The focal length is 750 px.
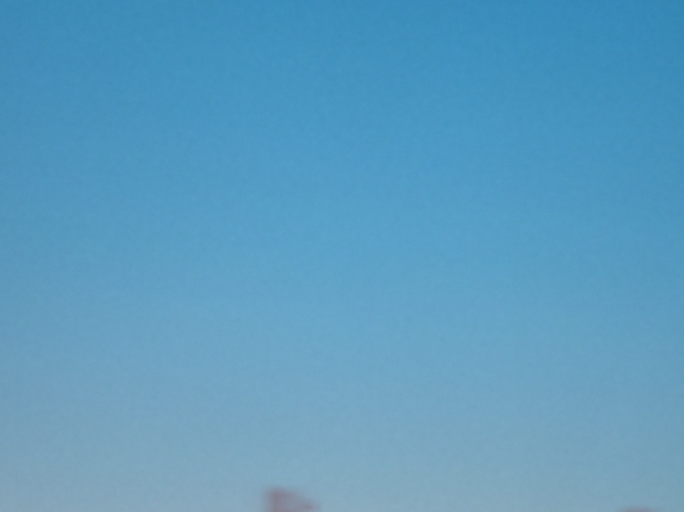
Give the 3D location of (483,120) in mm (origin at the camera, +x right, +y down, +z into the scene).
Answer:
(4, -4, 23)

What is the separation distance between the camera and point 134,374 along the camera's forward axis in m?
0.03

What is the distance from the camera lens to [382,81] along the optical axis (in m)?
0.02

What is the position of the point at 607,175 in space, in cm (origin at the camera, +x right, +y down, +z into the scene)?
(0.8, -0.3, 2.3)

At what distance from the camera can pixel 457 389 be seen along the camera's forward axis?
0.03 m

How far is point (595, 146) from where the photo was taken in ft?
0.07

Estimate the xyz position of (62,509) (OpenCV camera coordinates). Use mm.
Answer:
(-13, 11, 34)

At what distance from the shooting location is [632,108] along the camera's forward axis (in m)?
0.02

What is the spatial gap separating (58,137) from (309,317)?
0.40 inches

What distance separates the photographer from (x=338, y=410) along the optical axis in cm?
3.0

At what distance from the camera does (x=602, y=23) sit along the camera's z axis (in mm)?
21

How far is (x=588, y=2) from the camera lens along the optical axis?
20 millimetres

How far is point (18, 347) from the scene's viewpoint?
0.093 ft
